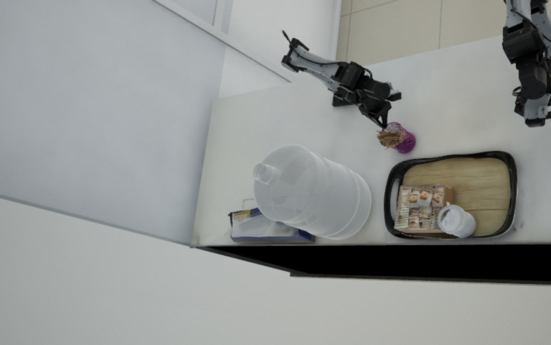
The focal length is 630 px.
Query: How much farther into the scene does the spot at pixel [144, 37] lie than the white jar located at [471, 227]? (in feet) Digits only.
Result: 2.6
Query: Which is closer to the camera if you compare the spot at pixel [97, 75] and the clear water jug located at [344, 195]?
Result: clear water jug located at [344, 195]
Query: What's the camera depth reading for the spot at pixel [434, 70]? (in feet) Digits only.
Result: 7.4
Query: Assess if the spot at pixel [8, 39] is at a larger distance from the camera than the spot at pixel [245, 90]. Answer yes or no.
Result: No.
Query: Quick one: depth of the spot at pixel [54, 147]? (in feet) Digits only.
Result: 7.8
Query: What is the Euclidean distance between the clear water jug located at [344, 195] and the white jar located at [471, 227]? (in feet) Digits only.
Result: 1.4
